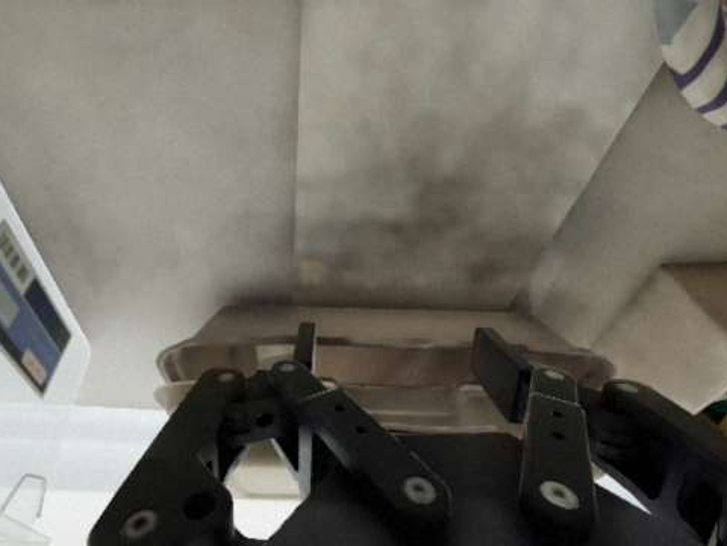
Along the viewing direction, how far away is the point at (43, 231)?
About 167mm.
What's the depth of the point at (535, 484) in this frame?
About 72mm.
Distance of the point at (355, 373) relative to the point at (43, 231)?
About 213mm.
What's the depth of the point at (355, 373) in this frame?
About 271mm.
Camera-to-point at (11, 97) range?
About 125mm.
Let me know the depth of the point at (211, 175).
About 155mm.
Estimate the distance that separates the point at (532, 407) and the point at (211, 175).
About 148mm.
